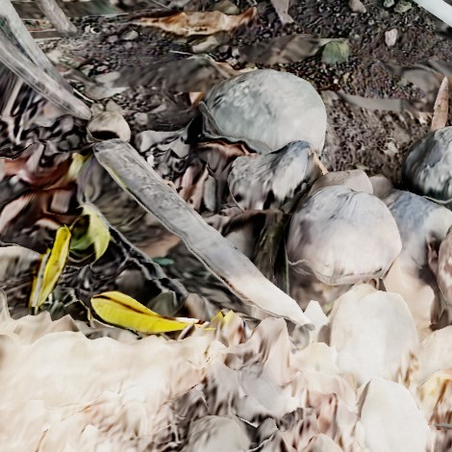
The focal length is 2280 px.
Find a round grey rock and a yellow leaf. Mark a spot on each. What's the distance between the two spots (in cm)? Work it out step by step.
Round grey rock: at (276, 123), depth ≈ 316.8 cm
Yellow leaf: at (122, 308), depth ≈ 299.8 cm
Gap in the image plane ≈ 32.1 cm
Depth gap = 316.8 - 299.8 = 17.0 cm
Straight-line distance = √(gap in the image plane² + depth gap²) = √(32.1² + 17.0²) = 36.3 cm
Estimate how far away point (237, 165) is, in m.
3.144
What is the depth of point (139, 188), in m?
3.089
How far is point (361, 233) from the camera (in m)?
3.004
